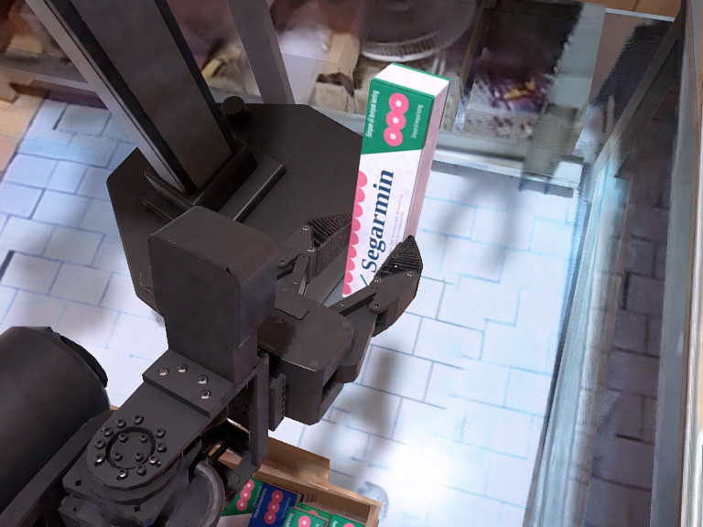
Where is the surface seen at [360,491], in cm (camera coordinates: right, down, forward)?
(1.9, 50.6, 127.4)

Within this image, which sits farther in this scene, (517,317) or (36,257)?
(36,257)

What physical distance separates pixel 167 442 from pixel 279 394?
0.079 meters

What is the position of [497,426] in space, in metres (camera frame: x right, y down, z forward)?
(0.330, 0.369, 1.300)

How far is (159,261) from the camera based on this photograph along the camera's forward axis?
237 mm

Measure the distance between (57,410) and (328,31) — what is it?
4.332 feet

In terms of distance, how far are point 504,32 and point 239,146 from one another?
790 mm

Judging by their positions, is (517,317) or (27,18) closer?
(517,317)

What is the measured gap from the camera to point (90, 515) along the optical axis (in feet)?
0.816

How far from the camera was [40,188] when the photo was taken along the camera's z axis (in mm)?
1661

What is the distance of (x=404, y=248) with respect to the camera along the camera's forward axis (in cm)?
42.4

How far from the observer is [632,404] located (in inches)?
50.88

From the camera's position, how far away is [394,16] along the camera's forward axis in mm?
1477

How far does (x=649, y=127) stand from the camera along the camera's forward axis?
156.0 cm

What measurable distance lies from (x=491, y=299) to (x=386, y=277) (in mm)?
1072

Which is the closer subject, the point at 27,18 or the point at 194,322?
the point at 194,322

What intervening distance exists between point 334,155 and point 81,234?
78.7cm

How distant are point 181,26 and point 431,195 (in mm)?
828

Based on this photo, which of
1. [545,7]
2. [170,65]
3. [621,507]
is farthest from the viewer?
[545,7]

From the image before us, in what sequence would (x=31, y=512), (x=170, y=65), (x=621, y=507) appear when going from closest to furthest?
(x=31, y=512), (x=170, y=65), (x=621, y=507)

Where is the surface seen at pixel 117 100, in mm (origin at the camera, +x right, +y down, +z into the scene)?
(-361, -252, 888)

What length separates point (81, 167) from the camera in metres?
1.676

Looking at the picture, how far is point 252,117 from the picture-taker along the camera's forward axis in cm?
134.6
